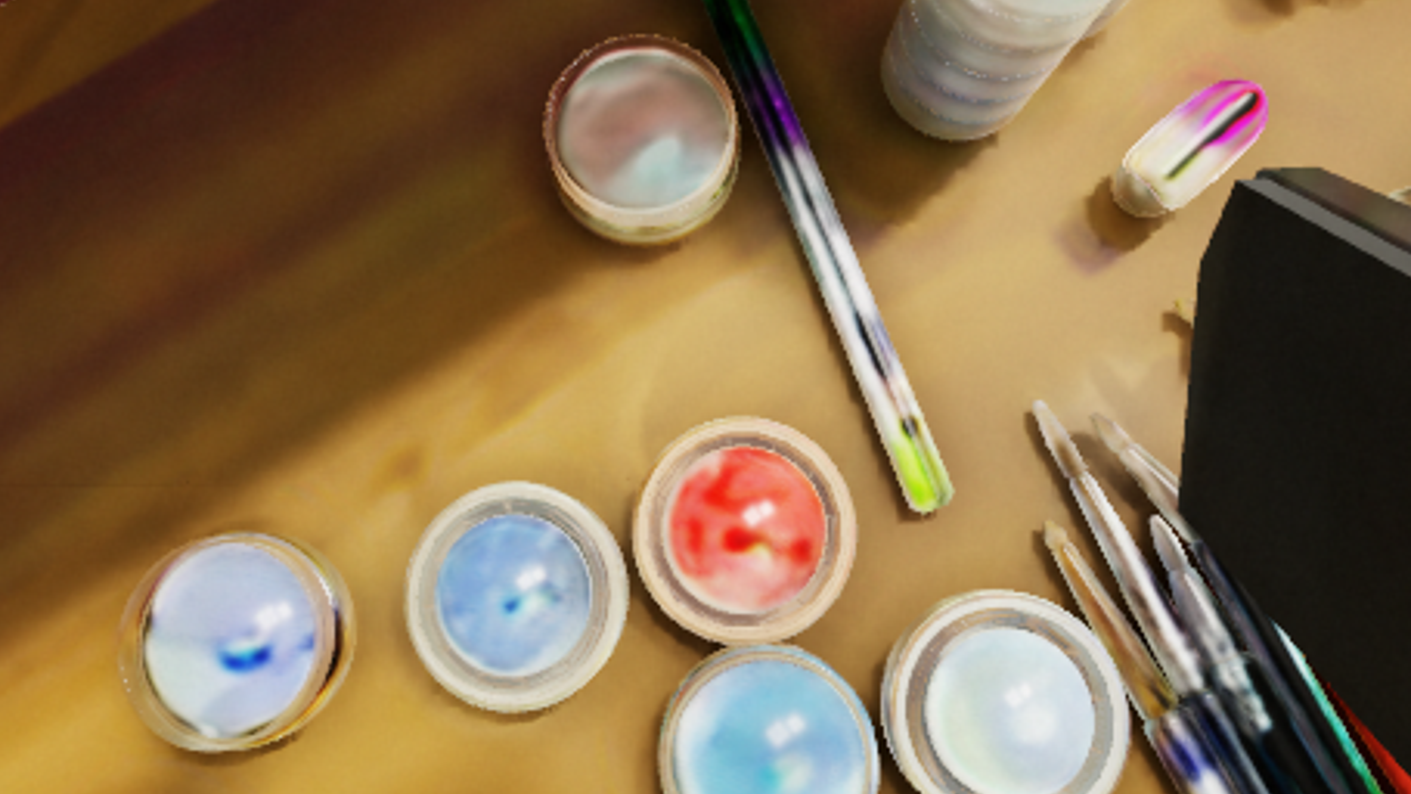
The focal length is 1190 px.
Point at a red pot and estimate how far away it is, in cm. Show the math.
Pixel: (717, 544)
Edge pixels: (745, 424), (745, 632)
Span in the image = 632 - 424 = 208 px
Physical span: about 3.4 cm
Distance = focal length * physical span / span in the image = 1190 * 3.4 / 208 = 19.5 cm
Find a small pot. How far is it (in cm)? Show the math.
Pixel: (603, 128)
Edge pixels: (638, 34), (638, 225)
Span in the image = 225 - 34 = 191 px
Physical span: about 3.7 cm
Distance = focal length * physical span / span in the image = 1190 * 3.7 / 191 = 23.1 cm
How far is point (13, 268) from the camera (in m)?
0.237
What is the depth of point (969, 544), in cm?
21.6
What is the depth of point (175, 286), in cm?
23.5
